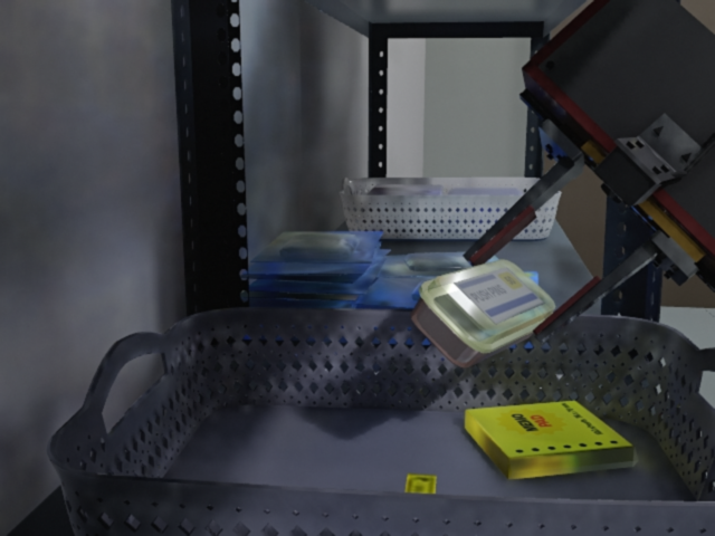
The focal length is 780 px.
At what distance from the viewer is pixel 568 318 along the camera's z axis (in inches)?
15.06

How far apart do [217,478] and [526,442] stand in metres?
0.186

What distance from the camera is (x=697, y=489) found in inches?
17.21

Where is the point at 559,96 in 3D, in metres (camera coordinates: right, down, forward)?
(0.100, -0.085, 0.389)

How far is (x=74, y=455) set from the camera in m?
0.365

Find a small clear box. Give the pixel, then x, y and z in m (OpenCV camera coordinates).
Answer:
(467, 299), at (0.052, 0.015, 0.368)

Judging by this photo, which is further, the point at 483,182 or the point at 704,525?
the point at 483,182

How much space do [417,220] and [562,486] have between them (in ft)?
2.502

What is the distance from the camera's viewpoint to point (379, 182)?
143.0cm

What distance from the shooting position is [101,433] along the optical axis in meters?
0.396

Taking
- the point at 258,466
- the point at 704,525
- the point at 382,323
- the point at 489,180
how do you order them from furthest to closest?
the point at 489,180 > the point at 382,323 > the point at 258,466 > the point at 704,525

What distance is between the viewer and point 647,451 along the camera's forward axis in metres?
0.496

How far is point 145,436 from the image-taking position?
0.453 meters

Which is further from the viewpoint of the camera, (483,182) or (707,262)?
(483,182)

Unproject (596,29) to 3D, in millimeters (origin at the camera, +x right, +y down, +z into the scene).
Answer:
(118, -118, 388)

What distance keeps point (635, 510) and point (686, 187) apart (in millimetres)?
156

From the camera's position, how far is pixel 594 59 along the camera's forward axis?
15.21 inches

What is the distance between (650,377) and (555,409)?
0.068m
